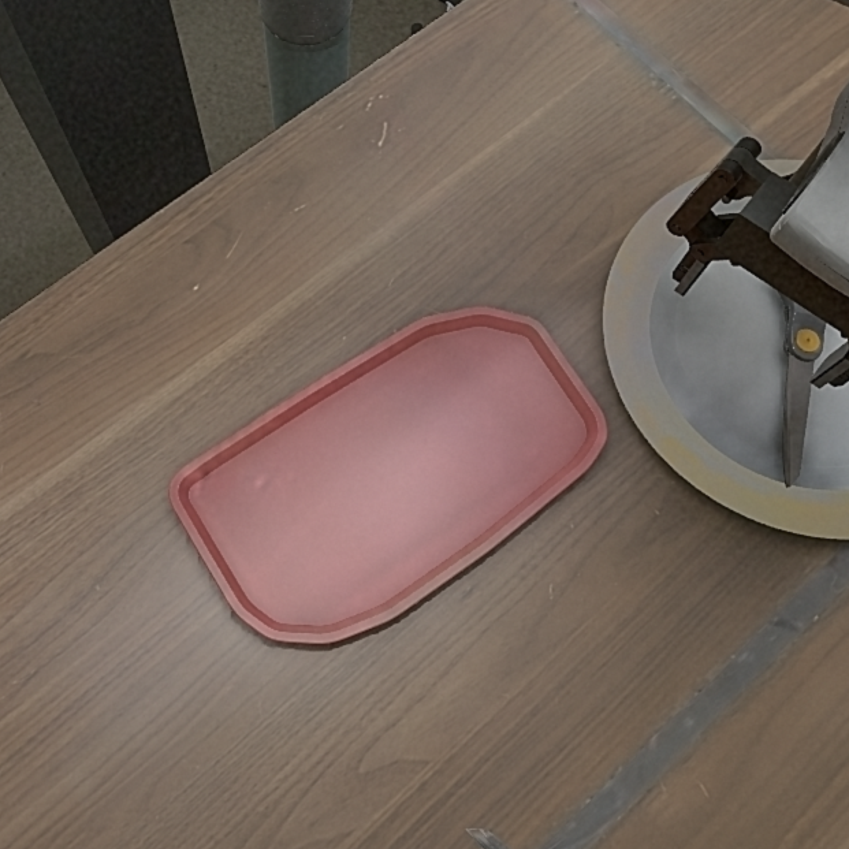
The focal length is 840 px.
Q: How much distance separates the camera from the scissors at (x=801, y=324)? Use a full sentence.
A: The distance between the lens and the scissors at (x=801, y=324) is 20.9 inches.
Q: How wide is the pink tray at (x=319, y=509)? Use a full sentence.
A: Edge to edge, the pink tray at (x=319, y=509) spans about 5.8 inches.
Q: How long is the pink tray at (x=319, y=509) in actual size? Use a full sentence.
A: The estimate for the length of the pink tray at (x=319, y=509) is 10.2 inches.
